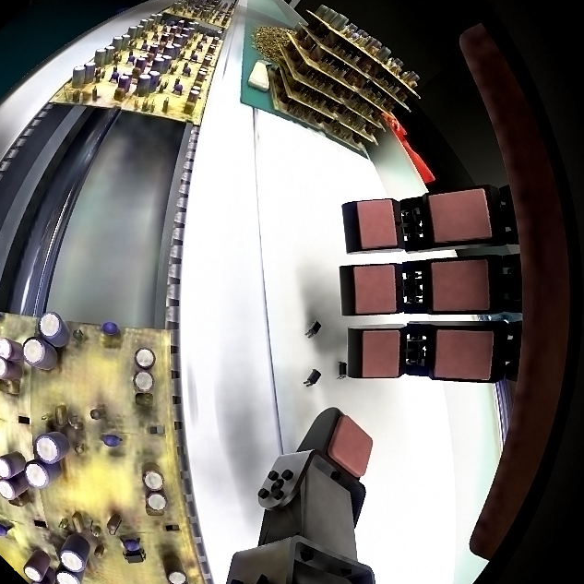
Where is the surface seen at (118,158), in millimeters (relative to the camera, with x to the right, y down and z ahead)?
(-230, -178, 278)

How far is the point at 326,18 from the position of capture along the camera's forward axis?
0.206m

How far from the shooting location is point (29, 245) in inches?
7.01

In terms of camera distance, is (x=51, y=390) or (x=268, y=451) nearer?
(x=51, y=390)

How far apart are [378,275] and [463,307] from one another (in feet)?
0.148

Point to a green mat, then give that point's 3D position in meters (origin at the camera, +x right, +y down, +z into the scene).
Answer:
(246, 92), at (-0.053, -0.232, 0.253)

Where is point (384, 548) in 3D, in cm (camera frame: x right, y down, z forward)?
(6.7, 18.6, 12.5)

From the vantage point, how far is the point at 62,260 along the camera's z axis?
0.204 meters

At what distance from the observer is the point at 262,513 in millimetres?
107

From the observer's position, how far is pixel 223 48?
29.0 cm

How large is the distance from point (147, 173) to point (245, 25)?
1.643ft

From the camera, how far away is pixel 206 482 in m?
0.102

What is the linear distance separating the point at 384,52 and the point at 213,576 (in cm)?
46.8

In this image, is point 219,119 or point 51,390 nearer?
point 51,390

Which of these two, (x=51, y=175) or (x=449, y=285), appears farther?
(x=51, y=175)

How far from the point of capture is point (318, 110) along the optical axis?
0.267 meters

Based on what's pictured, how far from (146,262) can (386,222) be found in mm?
240

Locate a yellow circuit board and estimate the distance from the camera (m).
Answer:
[155, 83], 0.172 m

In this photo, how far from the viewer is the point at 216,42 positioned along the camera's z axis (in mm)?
262
